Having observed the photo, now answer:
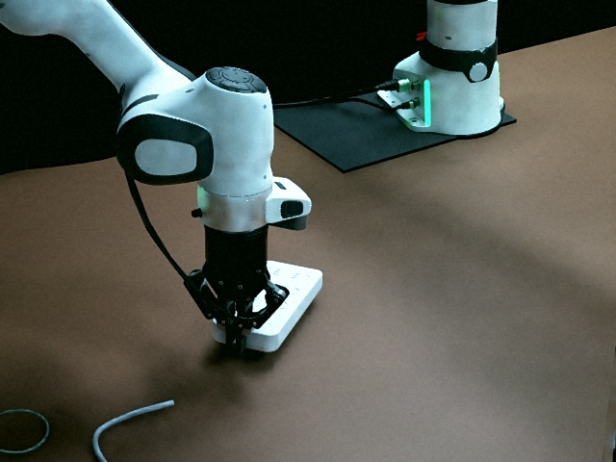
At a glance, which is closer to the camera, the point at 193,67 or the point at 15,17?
the point at 15,17

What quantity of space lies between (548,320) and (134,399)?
55.5cm

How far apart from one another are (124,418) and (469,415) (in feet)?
1.340

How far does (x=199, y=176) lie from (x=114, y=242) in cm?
48.4

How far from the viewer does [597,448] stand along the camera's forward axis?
5.864 ft

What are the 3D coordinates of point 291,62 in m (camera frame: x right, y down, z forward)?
(-0.028, -0.282, 2.582)

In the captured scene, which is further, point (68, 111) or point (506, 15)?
point (506, 15)

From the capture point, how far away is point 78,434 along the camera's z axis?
1805 millimetres

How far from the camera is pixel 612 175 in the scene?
2.391 meters

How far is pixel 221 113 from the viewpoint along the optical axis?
67.84 inches

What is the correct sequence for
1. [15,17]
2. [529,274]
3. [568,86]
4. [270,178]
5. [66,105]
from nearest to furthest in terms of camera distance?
[15,17]
[270,178]
[529,274]
[66,105]
[568,86]

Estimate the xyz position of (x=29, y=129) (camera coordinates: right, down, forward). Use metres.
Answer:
(-0.426, -0.155, 2.364)

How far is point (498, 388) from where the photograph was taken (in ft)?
6.203

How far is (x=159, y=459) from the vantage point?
1.764 metres

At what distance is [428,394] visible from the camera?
1.879 metres

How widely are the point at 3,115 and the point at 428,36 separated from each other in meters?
0.682

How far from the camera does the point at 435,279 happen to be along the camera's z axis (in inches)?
83.28

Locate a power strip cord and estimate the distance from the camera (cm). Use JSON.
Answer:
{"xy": [147, 408], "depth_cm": 182.7}
